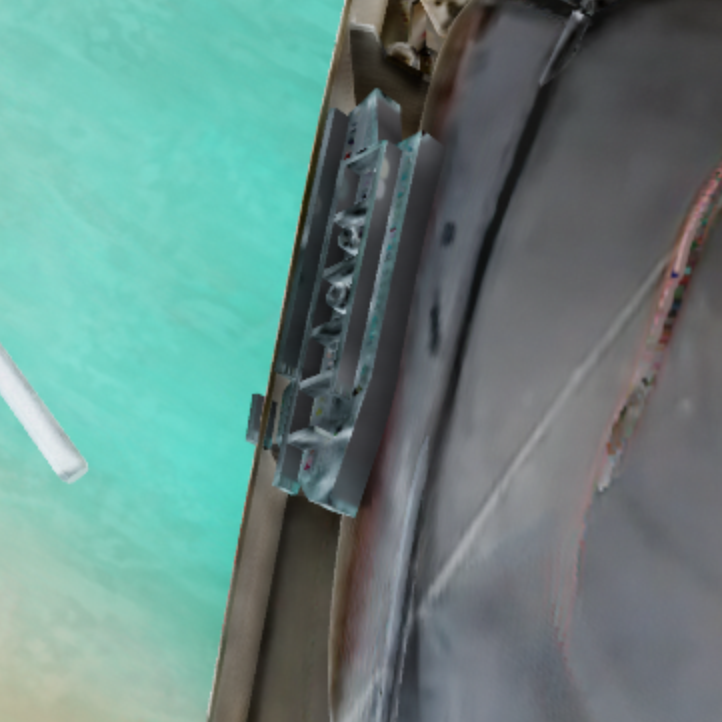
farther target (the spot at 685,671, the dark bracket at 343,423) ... the dark bracket at 343,423
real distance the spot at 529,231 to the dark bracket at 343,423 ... 78 mm
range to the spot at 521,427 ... 444 mm
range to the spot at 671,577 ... 409 mm
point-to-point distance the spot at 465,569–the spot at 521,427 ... 42 mm
